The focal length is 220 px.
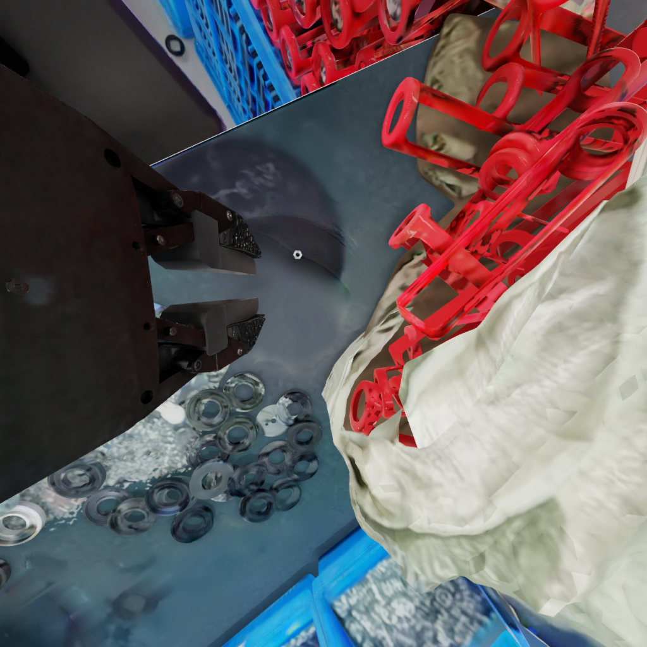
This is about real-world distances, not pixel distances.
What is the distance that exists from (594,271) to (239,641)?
0.612 meters

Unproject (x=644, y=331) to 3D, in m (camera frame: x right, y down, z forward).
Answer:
(0.195, 0.005, 0.133)

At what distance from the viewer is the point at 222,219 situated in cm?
12.8

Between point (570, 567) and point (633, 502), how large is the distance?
0.177ft

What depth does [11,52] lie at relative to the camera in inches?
14.29

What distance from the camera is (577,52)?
0.292m

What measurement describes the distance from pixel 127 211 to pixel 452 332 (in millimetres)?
355

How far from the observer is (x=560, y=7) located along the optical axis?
234mm

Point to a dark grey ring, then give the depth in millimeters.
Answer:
[301, 447], 294 millimeters

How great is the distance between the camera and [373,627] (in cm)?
28.9

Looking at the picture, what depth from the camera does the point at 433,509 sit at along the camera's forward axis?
0.147 metres

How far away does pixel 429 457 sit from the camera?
177 mm

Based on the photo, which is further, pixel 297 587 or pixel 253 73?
pixel 253 73

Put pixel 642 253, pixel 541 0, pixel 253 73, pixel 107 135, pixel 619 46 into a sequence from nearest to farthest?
pixel 107 135, pixel 642 253, pixel 541 0, pixel 619 46, pixel 253 73

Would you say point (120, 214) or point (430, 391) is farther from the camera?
point (430, 391)

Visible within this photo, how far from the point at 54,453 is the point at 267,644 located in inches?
19.23

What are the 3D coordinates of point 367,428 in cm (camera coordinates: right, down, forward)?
(4.3, 10.2, 21.4)

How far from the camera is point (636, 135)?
18.3 centimetres
